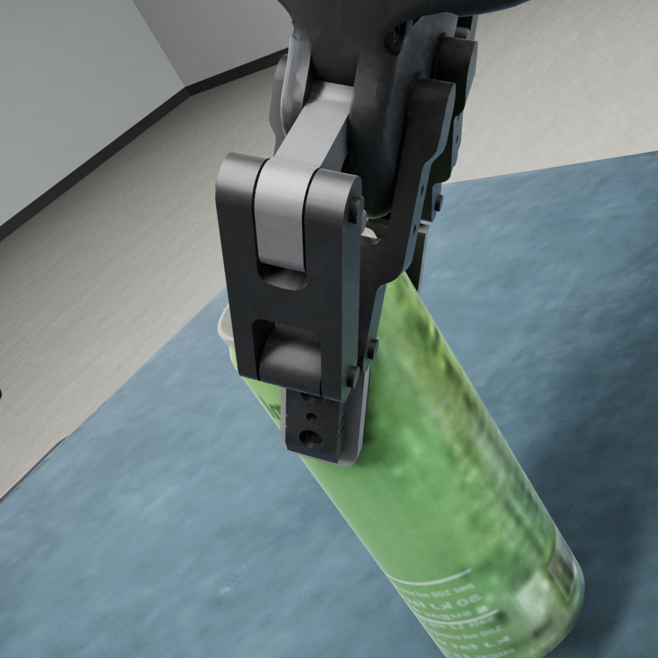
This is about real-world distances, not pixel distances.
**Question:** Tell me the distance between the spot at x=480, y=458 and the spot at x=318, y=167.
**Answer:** around 5.1 inches

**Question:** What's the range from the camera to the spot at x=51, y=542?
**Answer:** around 22.6 inches

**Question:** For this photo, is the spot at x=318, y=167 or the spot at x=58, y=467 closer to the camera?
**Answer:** the spot at x=318, y=167

